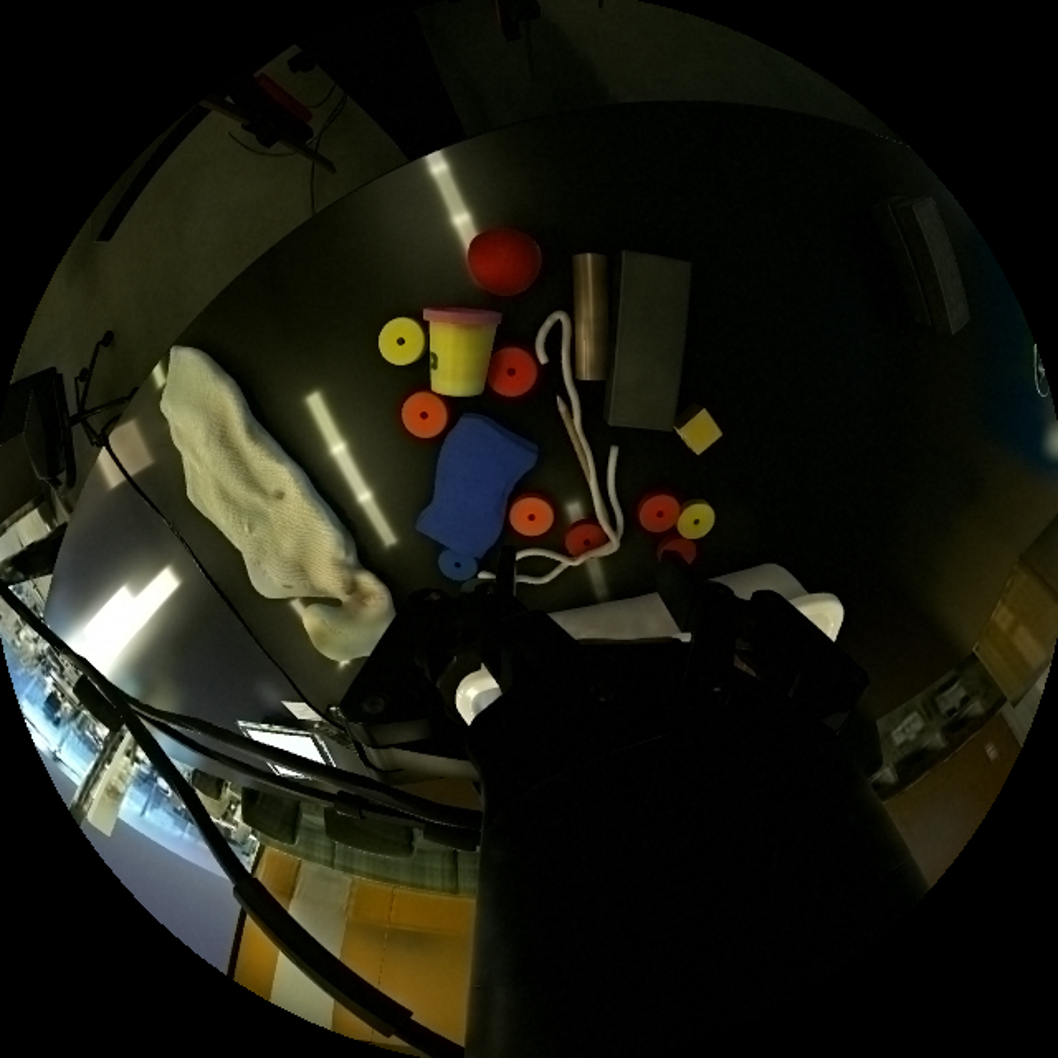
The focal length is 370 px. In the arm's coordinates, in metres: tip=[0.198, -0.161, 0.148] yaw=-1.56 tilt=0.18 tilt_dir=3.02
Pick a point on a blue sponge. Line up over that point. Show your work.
Blue sponge: pixel (465, 524)
Spot straight below the gripper: (568, 460)
Gap right in the picture: about -0.081 m
Gap up in the picture: about -0.050 m
Picture right, in the arm's axes = (cos(yaw), sin(yaw)) = (cos(-1.56), sin(-1.56)) = (0.011, -1.000)
Picture up, in the arm's axes = (-sin(yaw), cos(yaw)) = (1.000, 0.011)
Move = gap right * picture right + gap up * picture up = -0.081 * (0.011, -1.000) + (-0.050) * (1.000, 0.011) = (-0.051, 0.080) m
New position = tip + move = (0.198, -0.161) + (-0.051, 0.080) = (0.147, -0.081) m
Distance to move = sqrt((-0.051)^2 + 0.080^2) = 0.095 m
Lined up to begin with (within 0.02 m)? 0.095 >= 0.02, so no
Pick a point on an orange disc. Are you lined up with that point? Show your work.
Orange disc: pixel (419, 404)
Spot straight below the gripper: (568, 460)
Gap right in the picture: about -0.115 m
Gap up in the picture: about 0.046 m
Picture right, in the arm's axes = (cos(yaw), sin(yaw)) = (cos(-1.56), sin(-1.56)) = (0.011, -1.000)
Picture up, in the arm's axes = (-sin(yaw), cos(yaw)) = (1.000, 0.011)
Move = gap right * picture right + gap up * picture up = -0.115 * (0.011, -1.000) + 0.046 * (1.000, 0.011) = (0.045, 0.116) m
New position = tip + move = (0.198, -0.161) + (0.045, 0.116) = (0.243, -0.045) m
Distance to move = sqrt(0.045^2 + 0.116^2) = 0.124 m
Lined up (within 0.02 m)? 0.124 >= 0.02, so no
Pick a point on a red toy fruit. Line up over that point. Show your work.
Red toy fruit: pixel (490, 252)
Spot straight below the gripper: (568, 460)
Gap right in the picture: about -0.057 m
Gap up in the picture: about 0.152 m
Picture right, in the arm's axes = (cos(yaw), sin(yaw)) = (cos(-1.56), sin(-1.56)) = (0.011, -1.000)
Picture up, in the arm's axes = (-sin(yaw), cos(yaw)) = (1.000, 0.011)
Move = gap right * picture right + gap up * picture up = -0.057 * (0.011, -1.000) + 0.152 * (1.000, 0.011) = (0.151, 0.059) m
New position = tip + move = (0.198, -0.161) + (0.151, 0.059) = (0.349, -0.102) m
Distance to move = sqrt(0.151^2 + 0.059^2) = 0.162 m
Lined up to begin with (within 0.02 m)? 0.162 >= 0.02, so no
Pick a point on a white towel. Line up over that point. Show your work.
White towel: pixel (237, 475)
Spot straight below the gripper: (568, 460)
Gap right in the picture: about -0.296 m
Gap up in the picture: about 0.000 m
Picture right, in the arm's axes = (cos(yaw), sin(yaw)) = (cos(-1.56), sin(-1.56)) = (0.011, -1.000)
Picture up, in the arm's axes = (-sin(yaw), cos(yaw)) = (1.000, 0.011)
Move = gap right * picture right + gap up * picture up = -0.296 * (0.011, -1.000) + 0.000 * (1.000, 0.011) = (-0.003, 0.296) m
New position = tip + move = (0.198, -0.161) + (-0.003, 0.296) = (0.195, 0.135) m
Distance to move = sqrt((-0.003)^2 + 0.296^2) = 0.296 m
Lined up to begin with (within 0.02 m)? 0.296 >= 0.02, so no
